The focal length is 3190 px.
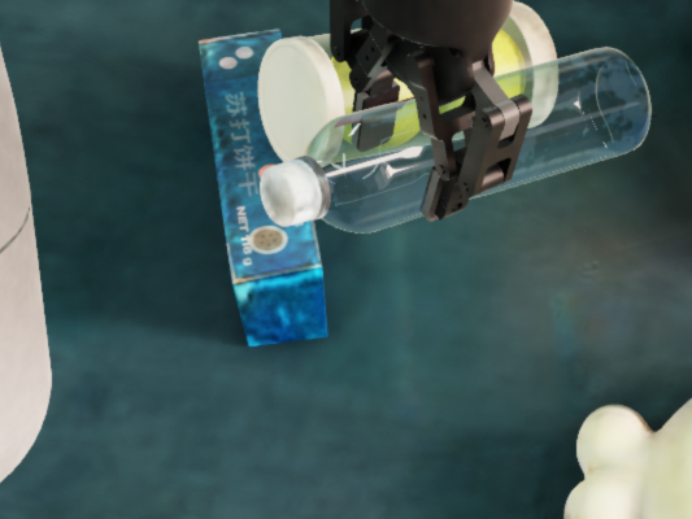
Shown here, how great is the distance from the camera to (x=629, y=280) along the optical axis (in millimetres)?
1722

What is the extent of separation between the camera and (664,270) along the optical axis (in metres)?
1.73

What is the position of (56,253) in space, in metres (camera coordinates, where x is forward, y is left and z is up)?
(1.789, 0.162, 0.003)

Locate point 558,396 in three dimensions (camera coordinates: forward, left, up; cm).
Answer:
(166.5, -11.1, -7.1)

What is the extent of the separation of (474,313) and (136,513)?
0.22 m

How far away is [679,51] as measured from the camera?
185.7 centimetres

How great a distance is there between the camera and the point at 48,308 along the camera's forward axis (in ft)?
5.76

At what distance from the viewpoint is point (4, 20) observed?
1.95m

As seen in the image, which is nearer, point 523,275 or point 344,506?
point 344,506

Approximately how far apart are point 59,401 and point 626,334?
0.998ft

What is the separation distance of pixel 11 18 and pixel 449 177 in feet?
1.56

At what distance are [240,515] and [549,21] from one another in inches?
16.37

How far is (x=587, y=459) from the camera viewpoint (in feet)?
5.20

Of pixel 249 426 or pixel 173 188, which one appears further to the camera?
pixel 173 188

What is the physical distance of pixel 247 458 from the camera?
1.66 m

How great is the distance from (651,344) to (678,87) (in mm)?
209

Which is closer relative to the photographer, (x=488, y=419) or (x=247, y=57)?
(x=488, y=419)

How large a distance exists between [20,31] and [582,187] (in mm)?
379

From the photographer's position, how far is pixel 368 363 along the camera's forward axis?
1.70 m

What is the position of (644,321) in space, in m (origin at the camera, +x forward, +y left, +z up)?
(1.699, -0.159, -0.033)

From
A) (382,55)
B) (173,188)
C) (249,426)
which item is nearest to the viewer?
(382,55)

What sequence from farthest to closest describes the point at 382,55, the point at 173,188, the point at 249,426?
the point at 173,188, the point at 249,426, the point at 382,55

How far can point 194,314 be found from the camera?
1.74 meters
